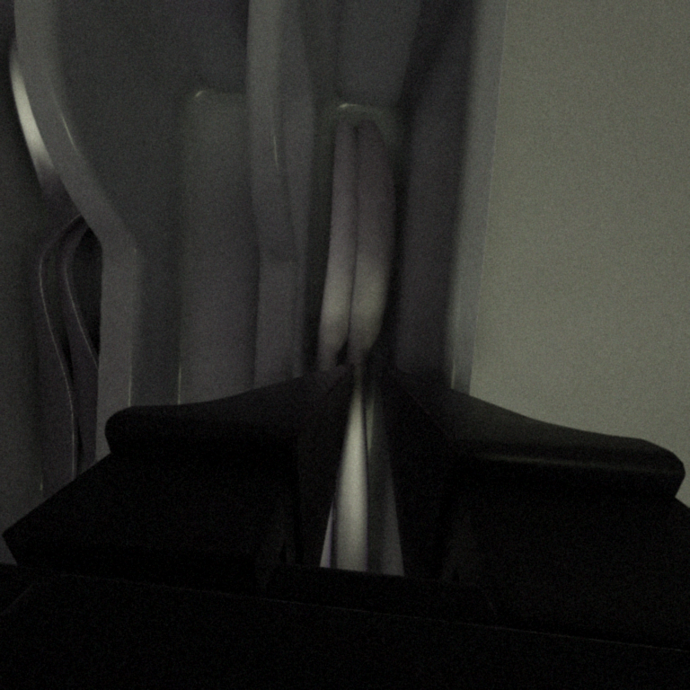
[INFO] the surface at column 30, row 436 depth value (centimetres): 12
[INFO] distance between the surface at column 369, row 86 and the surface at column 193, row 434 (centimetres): 16
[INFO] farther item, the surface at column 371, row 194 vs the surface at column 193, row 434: surface at column 371, row 194
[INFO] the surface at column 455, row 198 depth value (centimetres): 8
